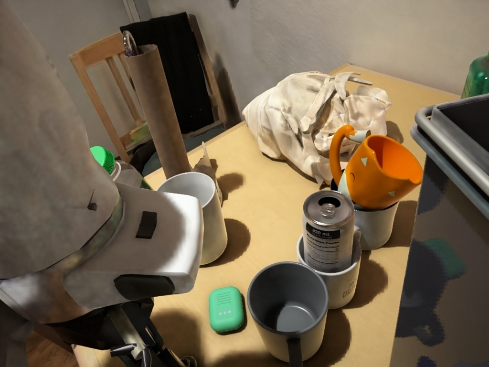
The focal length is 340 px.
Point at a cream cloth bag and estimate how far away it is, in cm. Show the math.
Pixel: (309, 105)
Edges: (272, 157), (368, 81)
Apparent size = √((368 − 272)² + (157 − 81)²) = 122 px
Real size ≈ 23.2 cm
Distance from the camera = focal length × real size / apparent size = 340 × 23.2 / 122 = 64.7 cm
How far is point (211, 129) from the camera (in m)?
1.445
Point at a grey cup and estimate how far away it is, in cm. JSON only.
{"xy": [294, 309], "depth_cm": 45.1}
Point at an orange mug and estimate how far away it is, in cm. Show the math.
Pixel: (390, 181)
Edges: (336, 130), (400, 199)
Apparent size = √((400 − 336)² + (199 − 130)²) = 94 px
Real size ≈ 12.1 cm
Distance from the camera = focal length × real size / apparent size = 340 × 12.1 / 94 = 43.8 cm
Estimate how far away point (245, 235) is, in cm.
56.3
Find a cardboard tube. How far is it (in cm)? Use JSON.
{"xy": [160, 98], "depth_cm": 47.6}
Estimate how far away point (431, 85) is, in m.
0.832
